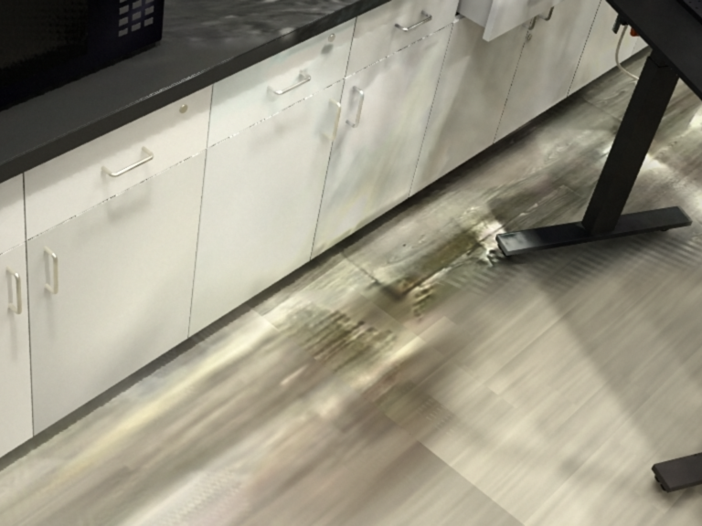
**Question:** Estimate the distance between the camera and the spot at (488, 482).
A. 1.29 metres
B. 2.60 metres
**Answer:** B.

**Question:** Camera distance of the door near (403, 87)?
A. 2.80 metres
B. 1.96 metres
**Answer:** A.

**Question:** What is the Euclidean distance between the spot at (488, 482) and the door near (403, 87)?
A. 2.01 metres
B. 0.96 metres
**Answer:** B.

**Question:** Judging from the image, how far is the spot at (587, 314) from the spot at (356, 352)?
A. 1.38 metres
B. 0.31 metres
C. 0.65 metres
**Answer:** C.

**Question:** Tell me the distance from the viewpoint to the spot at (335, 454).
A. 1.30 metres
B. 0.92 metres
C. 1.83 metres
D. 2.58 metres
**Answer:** D.

